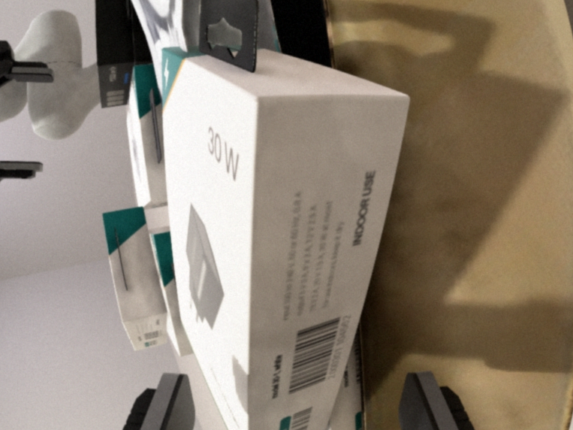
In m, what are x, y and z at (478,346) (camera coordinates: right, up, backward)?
(0.073, -0.049, -0.128)

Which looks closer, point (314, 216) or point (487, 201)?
point (314, 216)

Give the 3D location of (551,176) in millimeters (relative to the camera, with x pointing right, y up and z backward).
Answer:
(92, 14, -113)

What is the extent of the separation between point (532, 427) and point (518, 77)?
0.14 m

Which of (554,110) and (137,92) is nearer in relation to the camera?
(554,110)

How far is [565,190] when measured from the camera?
0.11 meters

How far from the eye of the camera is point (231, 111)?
0.08m

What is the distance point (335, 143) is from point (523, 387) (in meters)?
0.13

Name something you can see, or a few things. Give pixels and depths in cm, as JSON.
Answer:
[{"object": "white charger box", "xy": [140, 313], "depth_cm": 28.0}]

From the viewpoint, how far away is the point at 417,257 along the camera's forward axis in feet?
0.43

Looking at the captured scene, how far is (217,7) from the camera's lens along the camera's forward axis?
0.10 metres

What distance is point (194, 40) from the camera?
0.18 metres

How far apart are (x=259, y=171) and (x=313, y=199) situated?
15 millimetres

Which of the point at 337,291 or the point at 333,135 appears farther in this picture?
the point at 337,291

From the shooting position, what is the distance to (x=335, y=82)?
0.08 m

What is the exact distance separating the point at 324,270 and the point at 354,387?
0.08m

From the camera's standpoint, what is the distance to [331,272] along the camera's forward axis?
0.316 ft

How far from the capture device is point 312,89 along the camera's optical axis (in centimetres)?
7.4
